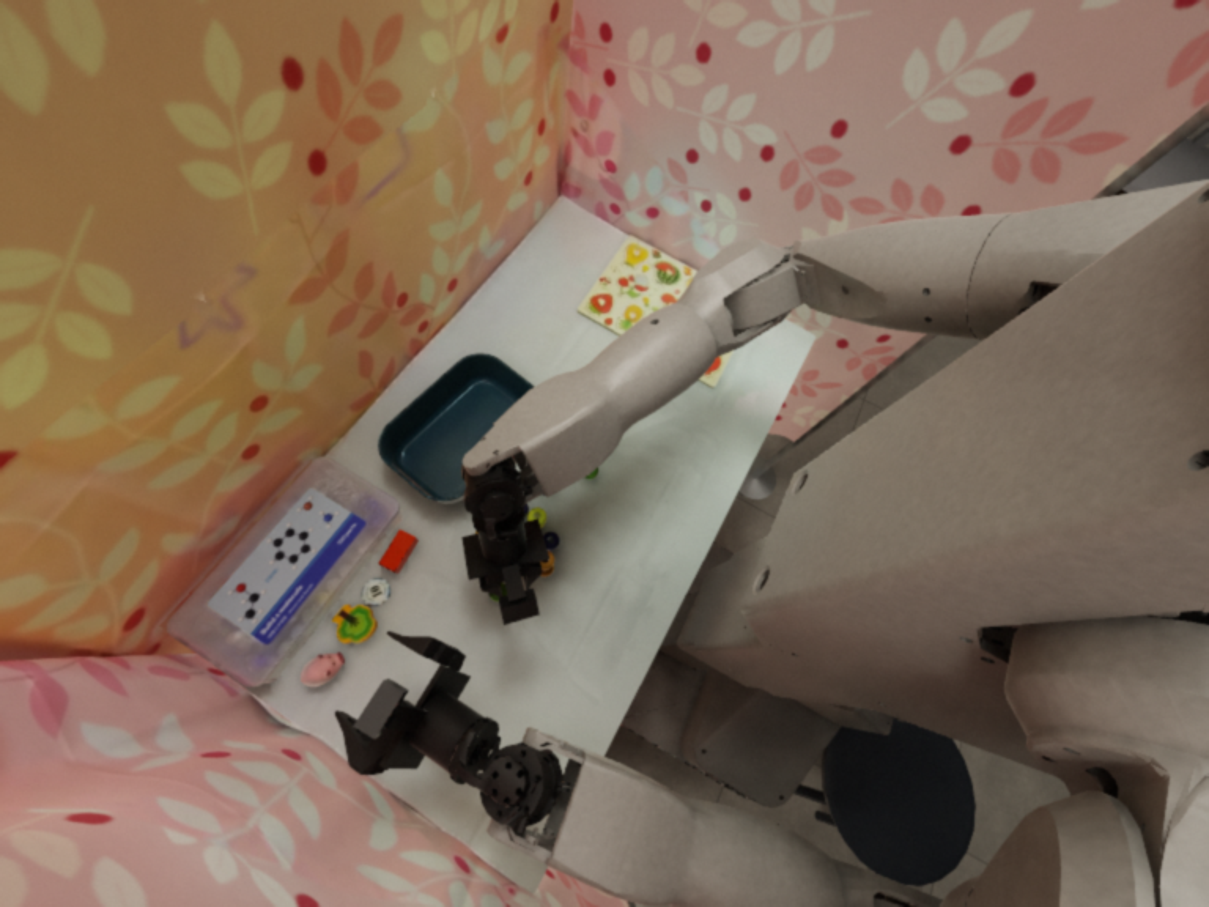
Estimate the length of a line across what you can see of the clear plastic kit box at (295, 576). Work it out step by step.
Physical span ≈ 15.3 cm
Edge pixels: (244, 536), (333, 606)
Span in the image = √((333 − 244)² + (606 − 536)²) = 113 px
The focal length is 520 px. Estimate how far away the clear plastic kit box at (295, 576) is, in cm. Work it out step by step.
Depth = focal length × physical span / span in the image = 520 × 15.3 / 113 = 70.4 cm
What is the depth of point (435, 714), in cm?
51.8
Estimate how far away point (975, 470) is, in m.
0.287
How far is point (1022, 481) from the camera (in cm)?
24.9
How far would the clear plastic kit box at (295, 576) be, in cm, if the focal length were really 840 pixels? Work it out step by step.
Depth = focal length × physical span / span in the image = 840 × 15.3 / 113 = 113.7 cm
